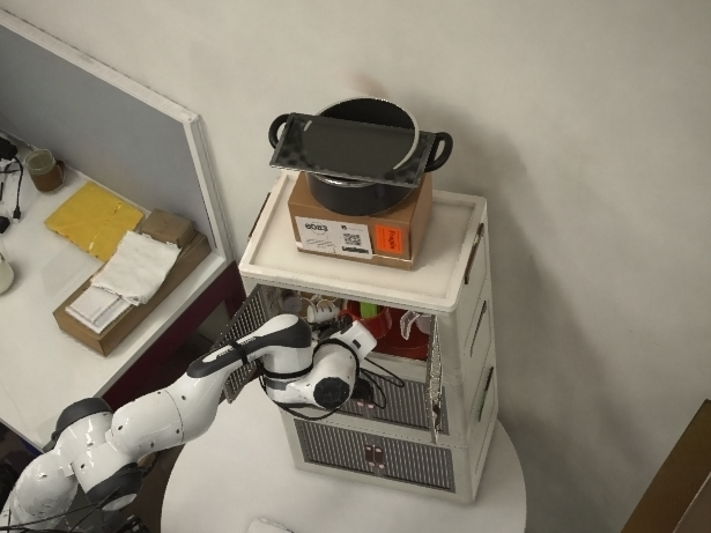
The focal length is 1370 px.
Question: What depth does the camera see the yellow envelope at (91, 208) at, in feet? A rough figure will do. Spell it out.
Answer: Fourteen feet.

Question: distance camera the dark flat tray at (333, 146)
In feet, please. A rough figure will do. Spell it out.
Answer: Nine feet.

Question: how far is it the dark flat tray at (333, 146) to the yellow envelope at (91, 208)
In feet, please. A rough figure will do. Spell it out.
Answer: Five feet.

Question: Could you tell me how far apart point (342, 103) and point (318, 380) really are, in feet? A rough figure will do. Spell it out.
Answer: Two feet.

Question: How far from the camera would you say point (97, 404) is, in feet? A rough figure will do. Spell it out.
Answer: Eight feet.

